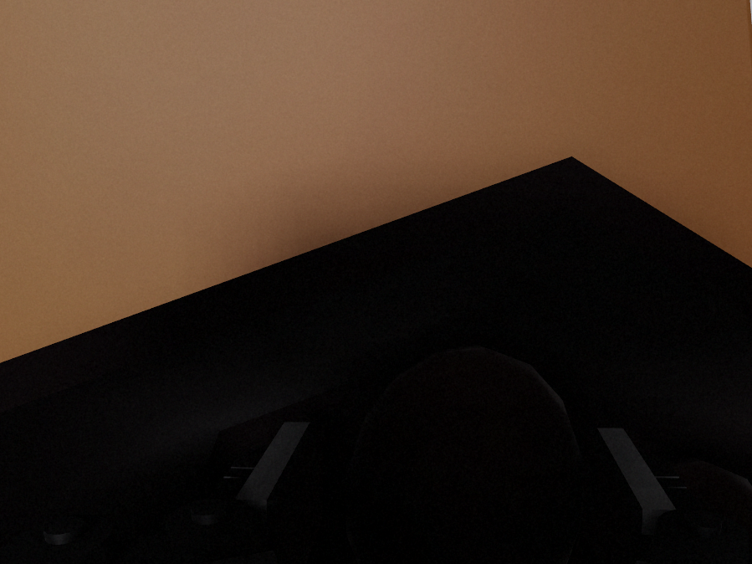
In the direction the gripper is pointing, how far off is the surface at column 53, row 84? around 14 millimeters
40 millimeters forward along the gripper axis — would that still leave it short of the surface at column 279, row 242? no
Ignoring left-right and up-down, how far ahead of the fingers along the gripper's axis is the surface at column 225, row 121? around 20 millimeters
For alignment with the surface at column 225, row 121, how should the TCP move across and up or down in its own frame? 48 millimeters left; 70 millimeters up
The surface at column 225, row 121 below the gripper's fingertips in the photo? no
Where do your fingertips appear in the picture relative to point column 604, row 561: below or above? above
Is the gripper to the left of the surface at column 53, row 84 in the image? no
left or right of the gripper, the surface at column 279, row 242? left
